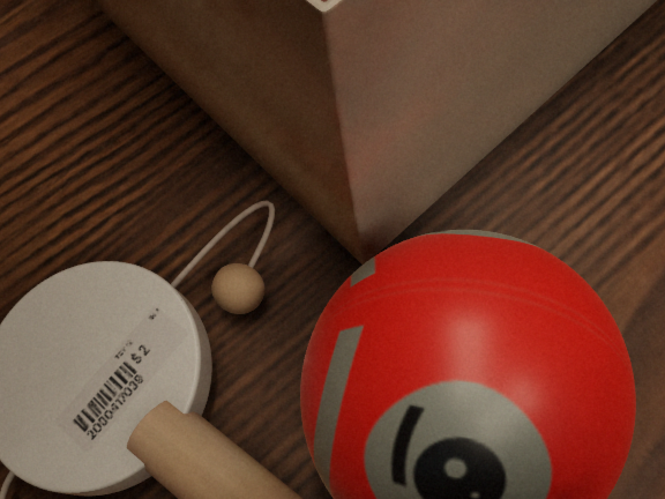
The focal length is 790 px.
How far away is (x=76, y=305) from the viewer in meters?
0.175

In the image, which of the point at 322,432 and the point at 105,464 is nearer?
the point at 322,432

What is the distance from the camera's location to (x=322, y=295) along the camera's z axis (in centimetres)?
18.2

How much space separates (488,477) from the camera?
0.113 meters

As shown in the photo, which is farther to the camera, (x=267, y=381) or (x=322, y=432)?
(x=267, y=381)

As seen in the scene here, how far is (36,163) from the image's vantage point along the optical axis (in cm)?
20.3

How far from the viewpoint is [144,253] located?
19.0 cm

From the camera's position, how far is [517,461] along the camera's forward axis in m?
0.113

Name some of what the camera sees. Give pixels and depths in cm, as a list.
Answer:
- white rattle drum [88,385]: 16.8 cm

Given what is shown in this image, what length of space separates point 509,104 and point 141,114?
0.094m

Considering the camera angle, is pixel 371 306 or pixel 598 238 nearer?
pixel 371 306

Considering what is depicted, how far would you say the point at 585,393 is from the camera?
4.58 inches

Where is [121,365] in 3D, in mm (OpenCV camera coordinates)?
(-44, 24, 168)

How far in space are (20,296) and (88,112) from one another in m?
0.051

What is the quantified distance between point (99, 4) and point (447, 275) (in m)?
0.138

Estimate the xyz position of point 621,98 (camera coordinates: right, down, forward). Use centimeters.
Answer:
(7.2, -3.7, 19.4)

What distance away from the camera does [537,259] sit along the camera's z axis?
0.422 ft
